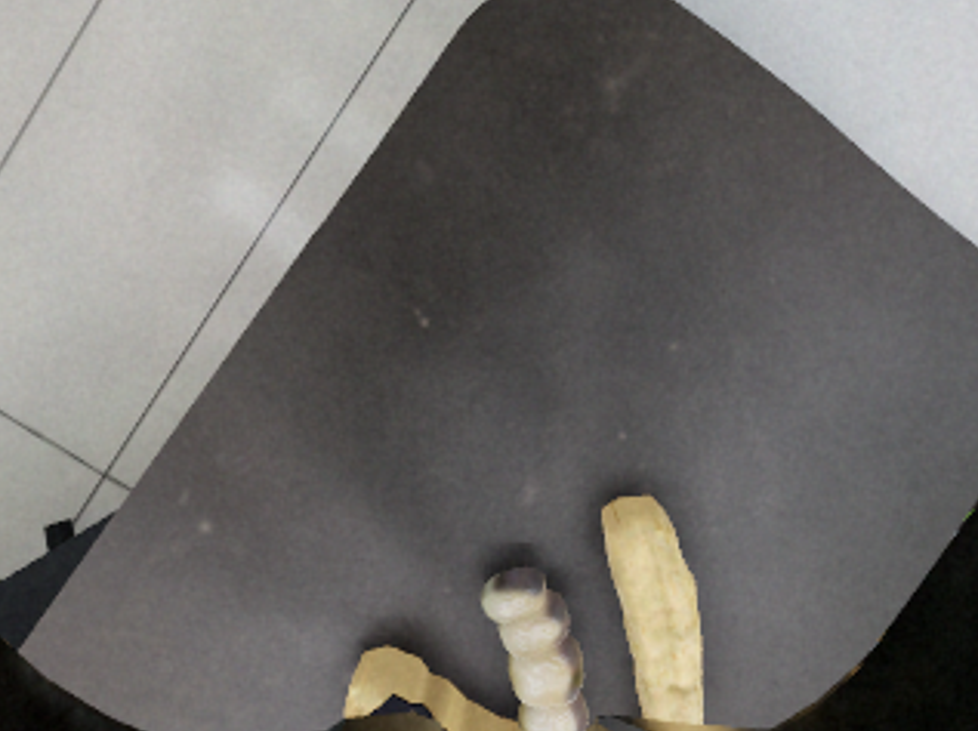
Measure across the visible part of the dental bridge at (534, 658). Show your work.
Real size: about 1.4 cm
Edge pixels: (509, 667), (579, 645)
Apparent size = sqrt((579 - 509)^2 + (667 - 645)^2) = 73 px
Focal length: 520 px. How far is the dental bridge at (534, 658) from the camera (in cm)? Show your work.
Distance = focal length * real size / apparent size = 520 * 1.4 / 73 = 10.0 cm
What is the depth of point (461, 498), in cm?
10.3
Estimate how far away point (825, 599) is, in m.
0.10
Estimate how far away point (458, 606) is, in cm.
10.5
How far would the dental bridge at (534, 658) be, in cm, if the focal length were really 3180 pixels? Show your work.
Distance = focal length * real size / apparent size = 3180 * 1.4 / 73 = 61.0 cm
